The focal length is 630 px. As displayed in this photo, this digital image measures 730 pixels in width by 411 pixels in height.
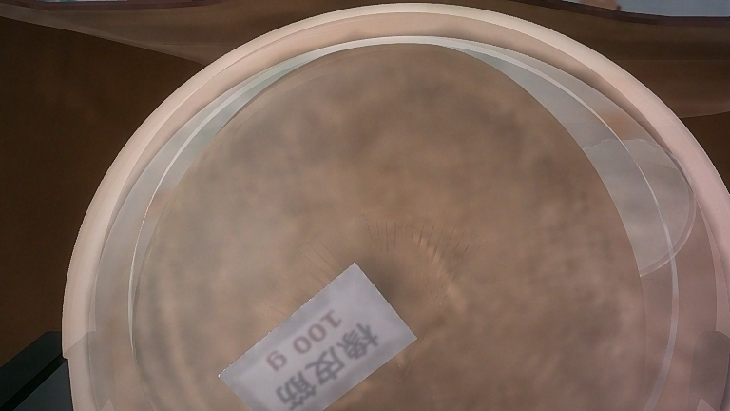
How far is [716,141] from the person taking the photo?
0.897 feet

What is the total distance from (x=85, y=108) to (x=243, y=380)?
10.7cm

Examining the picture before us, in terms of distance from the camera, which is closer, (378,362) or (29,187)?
(378,362)

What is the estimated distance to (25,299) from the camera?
134 millimetres

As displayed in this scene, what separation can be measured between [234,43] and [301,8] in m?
0.026

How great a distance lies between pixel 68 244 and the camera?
152mm

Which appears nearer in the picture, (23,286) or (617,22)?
(617,22)

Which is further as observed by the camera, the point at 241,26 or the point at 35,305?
the point at 35,305

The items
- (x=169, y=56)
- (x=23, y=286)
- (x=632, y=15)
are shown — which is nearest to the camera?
(x=632, y=15)

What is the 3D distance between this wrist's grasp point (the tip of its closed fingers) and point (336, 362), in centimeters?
2.1

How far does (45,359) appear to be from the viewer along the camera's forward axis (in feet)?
0.240

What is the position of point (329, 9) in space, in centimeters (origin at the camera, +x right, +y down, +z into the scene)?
(-0.5, -2.9, 9.3)

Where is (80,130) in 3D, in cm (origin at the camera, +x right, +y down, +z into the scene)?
(-7.0, -1.8, 15.4)

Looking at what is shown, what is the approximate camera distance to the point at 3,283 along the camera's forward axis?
127 mm

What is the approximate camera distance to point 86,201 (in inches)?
6.27

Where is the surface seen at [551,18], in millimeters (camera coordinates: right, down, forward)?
(23, -23, 78)

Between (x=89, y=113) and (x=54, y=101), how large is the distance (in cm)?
1.4

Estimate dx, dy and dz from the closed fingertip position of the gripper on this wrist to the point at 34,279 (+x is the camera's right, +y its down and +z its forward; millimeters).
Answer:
(-78, -9, 48)

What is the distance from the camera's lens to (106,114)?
16.3 centimetres

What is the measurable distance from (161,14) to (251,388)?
49mm

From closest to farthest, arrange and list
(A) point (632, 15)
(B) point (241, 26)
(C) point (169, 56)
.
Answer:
(A) point (632, 15) → (B) point (241, 26) → (C) point (169, 56)

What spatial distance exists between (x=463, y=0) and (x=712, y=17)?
28 mm

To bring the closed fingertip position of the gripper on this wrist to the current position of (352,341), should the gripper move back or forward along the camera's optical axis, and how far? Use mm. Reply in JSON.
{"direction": "back", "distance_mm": 18}

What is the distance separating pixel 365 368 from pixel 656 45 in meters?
0.060

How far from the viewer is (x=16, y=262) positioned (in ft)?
0.438

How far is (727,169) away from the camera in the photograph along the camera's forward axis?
260 millimetres

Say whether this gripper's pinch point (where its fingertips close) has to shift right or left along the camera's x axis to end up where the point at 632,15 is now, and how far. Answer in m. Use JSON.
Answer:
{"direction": "right", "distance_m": 0.025}
